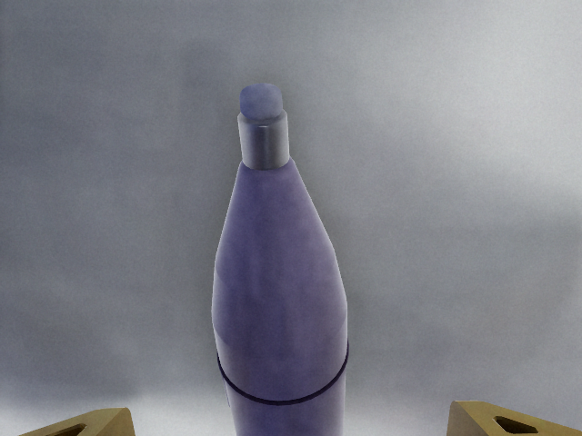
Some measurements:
Question: Give an estimate of the distance between the light purple tapered cylinder near (291,351) and pixel (356,323).
Answer: Roughly 3.2 centimetres.

Question: Identify whichever of pixel (356,323) and the light purple tapered cylinder near (291,351) lies farther from the camera.
Answer: Pixel (356,323).

Question: What's the camera depth reading for pixel (97,88)?
Answer: Roughly 6.2 centimetres.

Question: Let me know the depth of pixel (213,361).
Answer: Roughly 9.7 centimetres.

Question: Can you tell how far pixel (537,165) is from the camera?
Answer: Roughly 7.0 centimetres.

Question: What depth would a depth sensor at the camera report for pixel (534,242)?
Answer: Roughly 8.0 centimetres.

Question: Need depth of pixel (312,137) from the camera.
Answer: Roughly 6.7 centimetres.

Question: If I'm looking through this camera, how far away is pixel (217,144)?
Answer: Roughly 6.7 centimetres.

